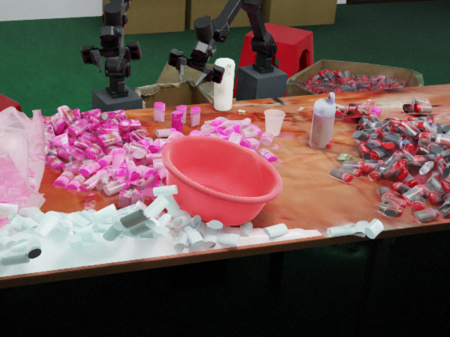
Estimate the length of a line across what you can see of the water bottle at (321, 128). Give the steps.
Actual span ≈ 11.4 cm
Opposite edges: (319, 149), (323, 115)
Span in pixels = √((323 - 319)² + (149 - 115)²) = 34 px
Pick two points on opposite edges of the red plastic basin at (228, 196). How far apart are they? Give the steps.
Actual span ≈ 29.6 cm
Opposite edges: (161, 158), (269, 201)
Span in pixels = √((269 - 161)² + (201 - 158)²) = 116 px
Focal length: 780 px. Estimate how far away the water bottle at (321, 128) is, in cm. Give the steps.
Depth = focal length × actual span / span in pixels = 780 × 11.4 / 34 = 261.5 cm
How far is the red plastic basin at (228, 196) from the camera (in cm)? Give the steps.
Depth = focal length × actual span / span in pixels = 780 × 29.6 / 116 = 199.0 cm
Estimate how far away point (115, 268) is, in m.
1.900
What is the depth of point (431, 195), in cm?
218.7
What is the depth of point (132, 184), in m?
2.204
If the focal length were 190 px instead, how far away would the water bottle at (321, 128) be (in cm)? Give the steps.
Depth = focal length × actual span / span in pixels = 190 × 11.4 / 34 = 63.7 cm
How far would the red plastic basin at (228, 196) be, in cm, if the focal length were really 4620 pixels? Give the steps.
Depth = focal length × actual span / span in pixels = 4620 × 29.6 / 116 = 1178.9 cm
